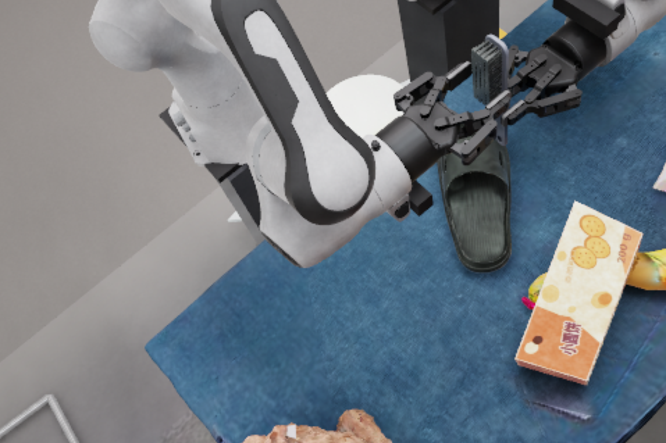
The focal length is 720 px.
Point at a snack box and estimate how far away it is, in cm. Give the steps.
Position in the image: (574, 345)
Edge pixels: (549, 374), (609, 218)
Span in the image = √((609 − 549)² + (374 − 218)²) = 167 px
True span ≈ 22.6 cm
Distance from the camera = focal length × true span / span in the image = 720 × 22.6 / 167 = 97.4 cm
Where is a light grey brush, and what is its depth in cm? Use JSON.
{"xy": [495, 63], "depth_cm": 86.8}
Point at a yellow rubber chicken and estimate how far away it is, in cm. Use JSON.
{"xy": [654, 274], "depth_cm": 99.0}
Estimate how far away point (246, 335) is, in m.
1.13
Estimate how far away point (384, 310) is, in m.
1.10
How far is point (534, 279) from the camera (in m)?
1.07
